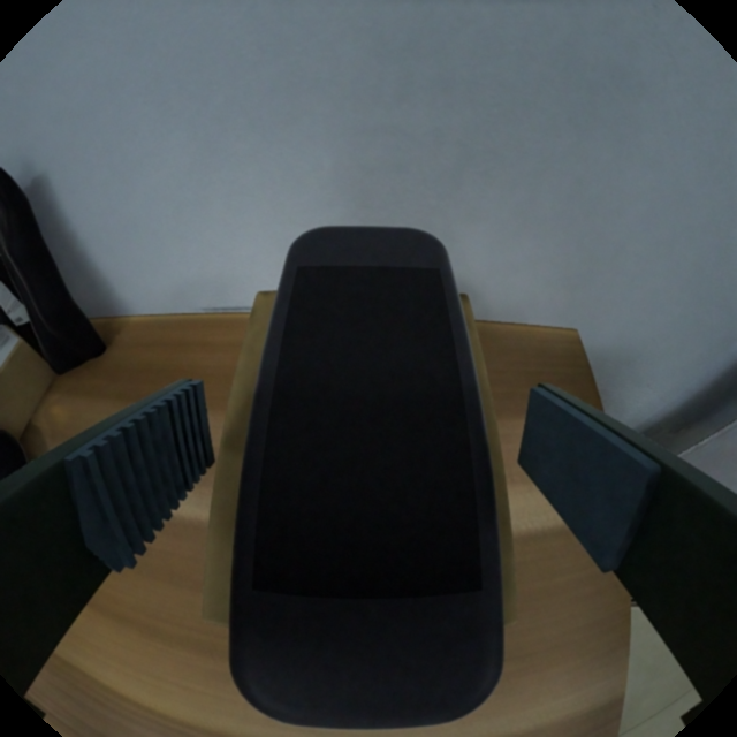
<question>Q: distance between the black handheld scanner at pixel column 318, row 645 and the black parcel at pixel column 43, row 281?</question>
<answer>0.345 meters</answer>
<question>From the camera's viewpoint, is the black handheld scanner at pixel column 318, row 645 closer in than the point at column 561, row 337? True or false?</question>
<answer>true</answer>
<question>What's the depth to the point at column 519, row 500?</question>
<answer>0.220 meters</answer>
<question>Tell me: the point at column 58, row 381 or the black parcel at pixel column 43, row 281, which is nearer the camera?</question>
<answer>the black parcel at pixel column 43, row 281</answer>
